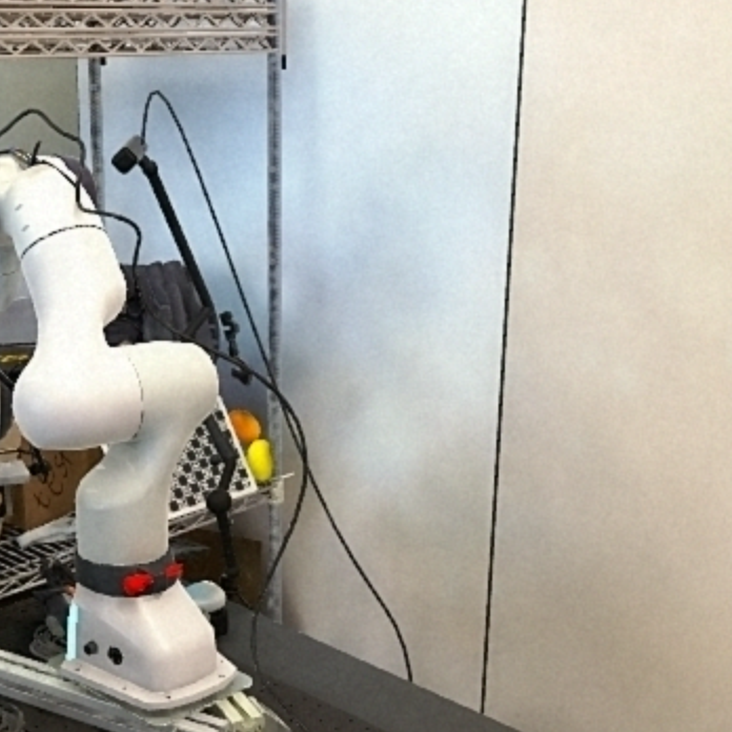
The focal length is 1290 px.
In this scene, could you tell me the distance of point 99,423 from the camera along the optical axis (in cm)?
141.8

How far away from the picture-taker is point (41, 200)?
1.503 meters

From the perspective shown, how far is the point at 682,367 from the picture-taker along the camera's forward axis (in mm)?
2022

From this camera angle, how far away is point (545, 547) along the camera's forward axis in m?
2.238

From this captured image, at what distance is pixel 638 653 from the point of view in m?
2.156

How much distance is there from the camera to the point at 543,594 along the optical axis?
225.7cm

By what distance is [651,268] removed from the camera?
202.9cm

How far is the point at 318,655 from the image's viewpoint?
1.722m

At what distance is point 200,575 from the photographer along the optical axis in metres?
2.789
